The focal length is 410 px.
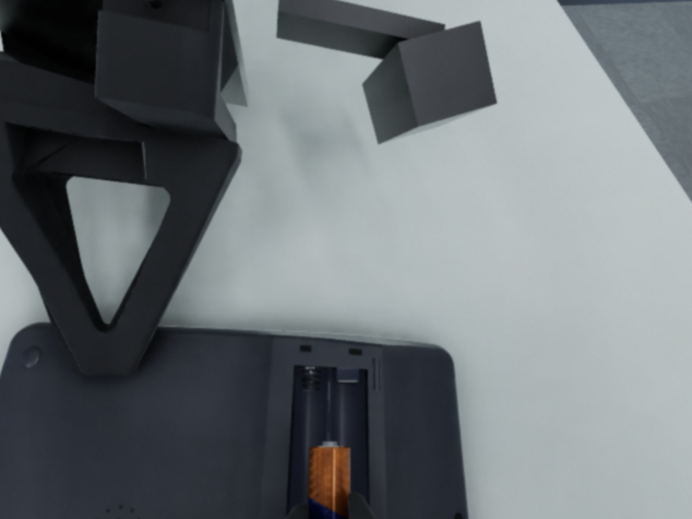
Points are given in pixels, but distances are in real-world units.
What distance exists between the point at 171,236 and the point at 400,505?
102 millimetres

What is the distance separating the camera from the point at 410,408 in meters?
0.138

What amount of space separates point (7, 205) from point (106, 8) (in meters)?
0.060

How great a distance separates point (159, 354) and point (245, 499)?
2.02 inches

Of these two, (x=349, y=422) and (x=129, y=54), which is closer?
(x=129, y=54)

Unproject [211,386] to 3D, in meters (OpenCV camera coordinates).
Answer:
(-0.043, 0.040, 0.130)

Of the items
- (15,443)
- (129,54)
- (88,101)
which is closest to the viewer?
(129,54)

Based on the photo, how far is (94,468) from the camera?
0.118 metres

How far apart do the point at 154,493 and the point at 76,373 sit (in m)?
0.043

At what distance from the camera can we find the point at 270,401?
128 millimetres

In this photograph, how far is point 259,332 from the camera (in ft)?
0.456

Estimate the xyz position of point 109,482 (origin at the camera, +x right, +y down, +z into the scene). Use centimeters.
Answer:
(-6.8, 6.4, 11.7)

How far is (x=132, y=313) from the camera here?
4.69 inches

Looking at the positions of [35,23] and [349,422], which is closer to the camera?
[35,23]

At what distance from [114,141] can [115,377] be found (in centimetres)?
7.2

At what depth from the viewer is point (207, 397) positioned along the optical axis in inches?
5.08

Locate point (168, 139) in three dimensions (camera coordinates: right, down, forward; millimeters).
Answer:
(-43, -29, 99)

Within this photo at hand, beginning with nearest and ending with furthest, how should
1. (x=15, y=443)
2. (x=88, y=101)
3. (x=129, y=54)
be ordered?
(x=129, y=54), (x=88, y=101), (x=15, y=443)

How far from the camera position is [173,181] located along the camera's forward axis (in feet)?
0.340

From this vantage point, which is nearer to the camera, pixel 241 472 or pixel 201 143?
pixel 201 143

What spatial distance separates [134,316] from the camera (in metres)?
0.119

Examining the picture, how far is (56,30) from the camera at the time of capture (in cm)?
10.6

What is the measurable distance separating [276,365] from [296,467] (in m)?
0.032
